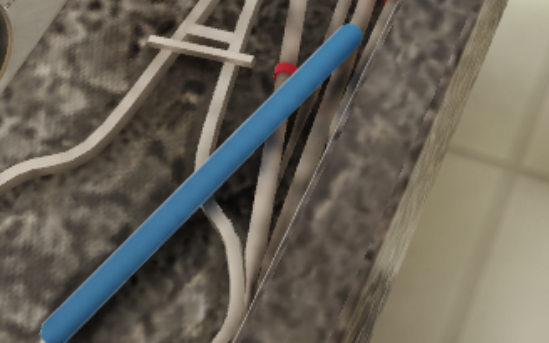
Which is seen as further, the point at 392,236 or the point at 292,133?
the point at 292,133

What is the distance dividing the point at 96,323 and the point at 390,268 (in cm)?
7.1

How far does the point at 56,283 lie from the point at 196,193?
41mm

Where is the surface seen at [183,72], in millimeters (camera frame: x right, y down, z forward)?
(-25, -27, 252)

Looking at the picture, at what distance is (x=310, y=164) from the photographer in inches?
8.91

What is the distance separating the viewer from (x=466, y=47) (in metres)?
0.224

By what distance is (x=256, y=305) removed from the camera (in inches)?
7.69

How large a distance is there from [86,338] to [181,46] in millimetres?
81

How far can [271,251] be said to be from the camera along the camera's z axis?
216mm

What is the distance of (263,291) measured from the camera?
0.645 ft

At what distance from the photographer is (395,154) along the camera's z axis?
209mm

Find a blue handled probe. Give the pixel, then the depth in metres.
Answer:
(77, 312), 0.211 metres

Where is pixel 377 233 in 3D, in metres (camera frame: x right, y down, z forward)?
(0.023, 0.014, 0.200)

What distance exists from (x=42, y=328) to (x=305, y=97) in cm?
8.3

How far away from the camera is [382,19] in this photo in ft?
0.801

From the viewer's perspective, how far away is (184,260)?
0.733ft
